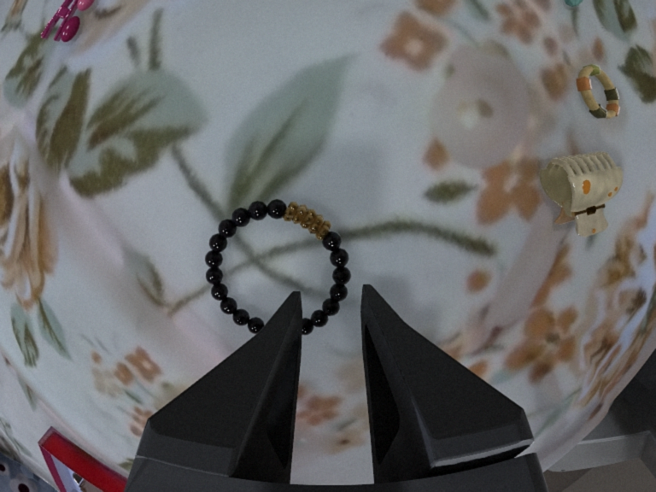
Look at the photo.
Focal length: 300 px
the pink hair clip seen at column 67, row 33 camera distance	86 millimetres
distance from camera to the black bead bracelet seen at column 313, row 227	113 millimetres
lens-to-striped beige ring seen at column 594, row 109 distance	98 millimetres
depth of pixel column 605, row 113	95 millimetres
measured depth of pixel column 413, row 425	45 millimetres
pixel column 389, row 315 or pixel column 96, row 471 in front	pixel column 389, row 315
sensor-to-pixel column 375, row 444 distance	79 millimetres
